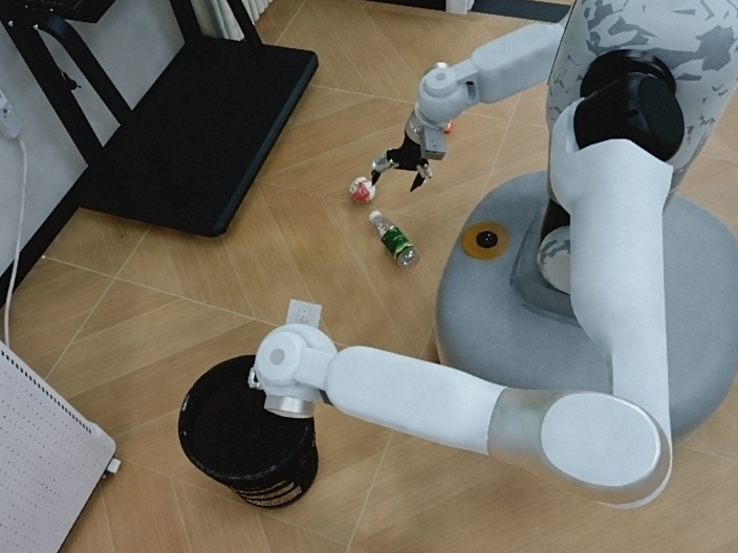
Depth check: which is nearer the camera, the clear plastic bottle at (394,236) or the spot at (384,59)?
the clear plastic bottle at (394,236)
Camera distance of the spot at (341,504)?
134 cm
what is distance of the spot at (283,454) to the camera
140 cm
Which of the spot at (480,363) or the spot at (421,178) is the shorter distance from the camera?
the spot at (480,363)
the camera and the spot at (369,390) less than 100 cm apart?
yes
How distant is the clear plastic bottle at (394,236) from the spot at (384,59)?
74 cm
